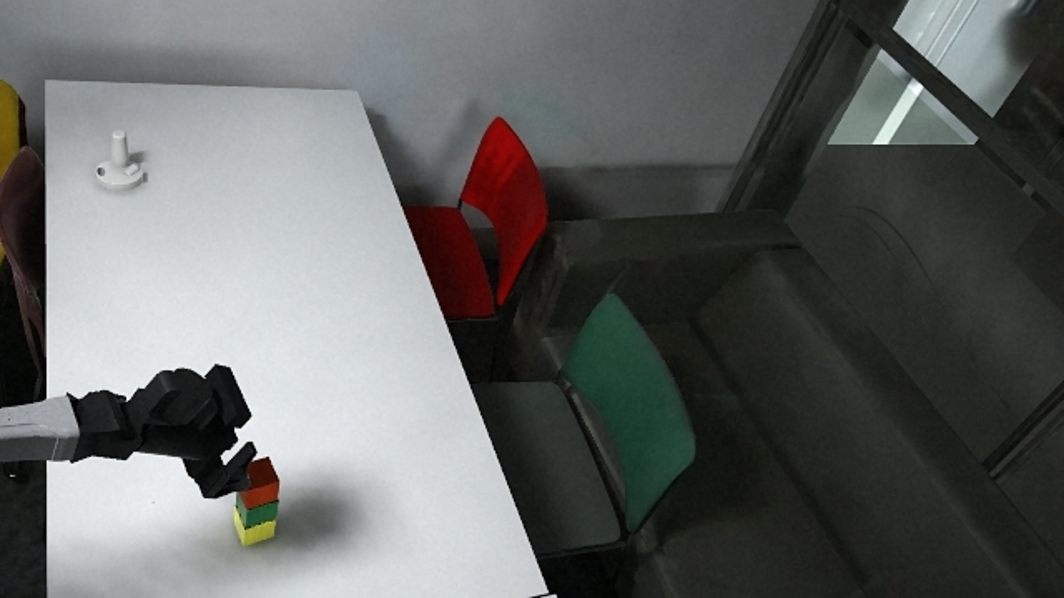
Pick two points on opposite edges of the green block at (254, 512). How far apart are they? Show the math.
Actual size ~ 6.2 cm
Opposite edges: (238, 509), (277, 517)
Apparent size = sqrt((277 - 238)**2 + (517 - 509)**2) = 40 px
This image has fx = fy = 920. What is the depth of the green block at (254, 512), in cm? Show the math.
Distance = focal length * actual size / apparent size = 920 * 6.2 / 40 = 142.6 cm
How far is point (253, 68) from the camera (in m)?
2.428
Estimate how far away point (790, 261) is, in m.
2.581
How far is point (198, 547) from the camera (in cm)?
144.2
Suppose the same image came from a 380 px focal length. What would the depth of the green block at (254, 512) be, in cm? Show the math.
Distance = focal length * actual size / apparent size = 380 * 6.2 / 40 = 58.9 cm
